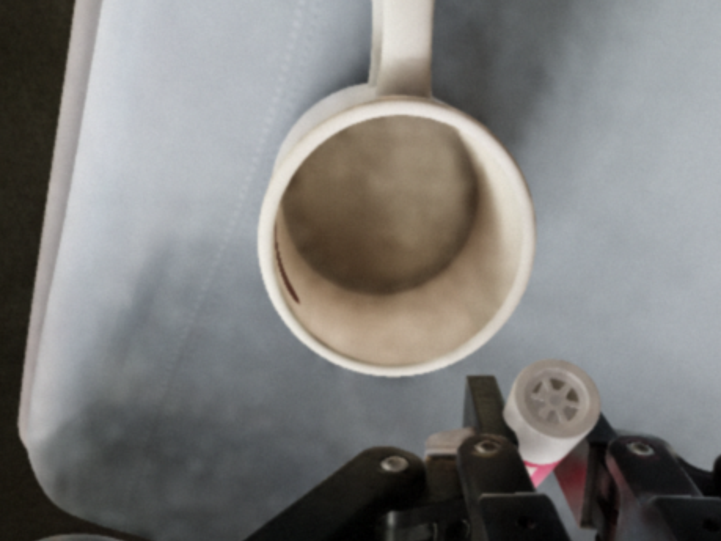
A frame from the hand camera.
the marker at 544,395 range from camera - 0.129 meters.
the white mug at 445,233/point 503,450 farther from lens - The white mug at 445,233.
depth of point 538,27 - 0.286 meters.
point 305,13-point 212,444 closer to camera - Point 305,13.
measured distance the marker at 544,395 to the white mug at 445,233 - 0.179 meters.
